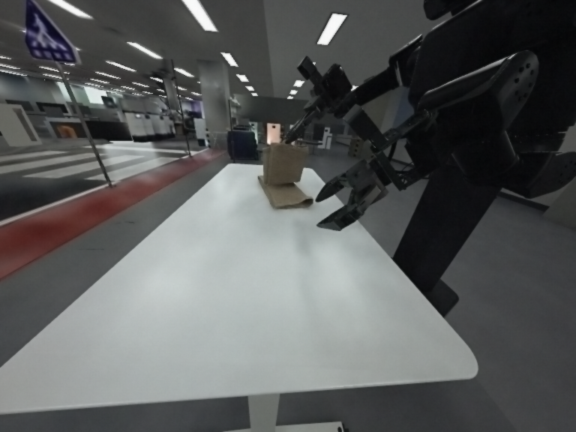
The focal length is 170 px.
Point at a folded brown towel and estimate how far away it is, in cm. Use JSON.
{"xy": [277, 177], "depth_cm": 73.4}
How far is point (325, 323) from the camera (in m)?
0.27
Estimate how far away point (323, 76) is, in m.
0.53
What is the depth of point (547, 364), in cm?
92.6
